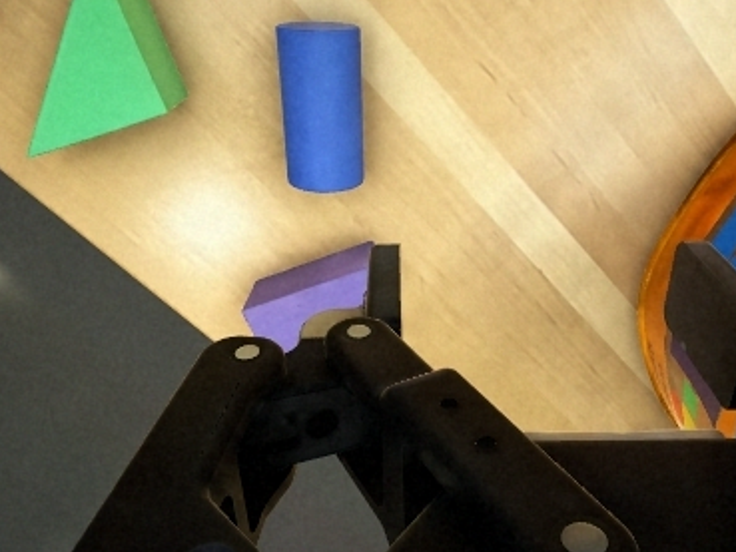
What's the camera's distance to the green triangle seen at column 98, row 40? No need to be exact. around 12 in
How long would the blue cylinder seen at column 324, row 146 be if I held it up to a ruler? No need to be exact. around 3 in
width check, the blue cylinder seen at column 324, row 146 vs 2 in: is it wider no
